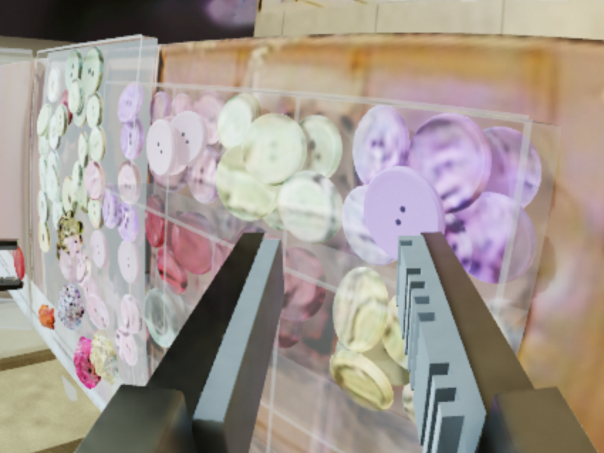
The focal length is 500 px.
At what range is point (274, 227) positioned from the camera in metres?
0.174

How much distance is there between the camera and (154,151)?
0.206 meters

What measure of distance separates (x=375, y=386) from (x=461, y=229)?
0.055m

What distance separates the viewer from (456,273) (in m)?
0.066

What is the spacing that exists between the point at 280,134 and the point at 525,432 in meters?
0.137

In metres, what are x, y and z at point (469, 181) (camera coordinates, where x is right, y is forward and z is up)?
(0.041, 0.116, 0.011)

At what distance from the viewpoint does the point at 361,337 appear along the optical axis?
0.144 meters

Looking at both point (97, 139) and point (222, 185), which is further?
point (97, 139)

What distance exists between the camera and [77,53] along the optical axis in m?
0.289

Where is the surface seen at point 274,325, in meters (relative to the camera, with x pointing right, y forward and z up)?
(-0.004, 0.073, -0.015)

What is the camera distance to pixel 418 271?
0.068 m

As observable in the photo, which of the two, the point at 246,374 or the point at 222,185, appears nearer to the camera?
the point at 246,374

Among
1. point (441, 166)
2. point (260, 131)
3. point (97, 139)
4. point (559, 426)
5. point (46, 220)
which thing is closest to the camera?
point (559, 426)

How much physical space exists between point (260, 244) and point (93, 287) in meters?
0.255

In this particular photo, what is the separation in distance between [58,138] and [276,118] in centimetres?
23.0

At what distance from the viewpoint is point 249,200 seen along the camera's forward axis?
0.571 feet

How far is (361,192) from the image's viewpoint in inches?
5.59
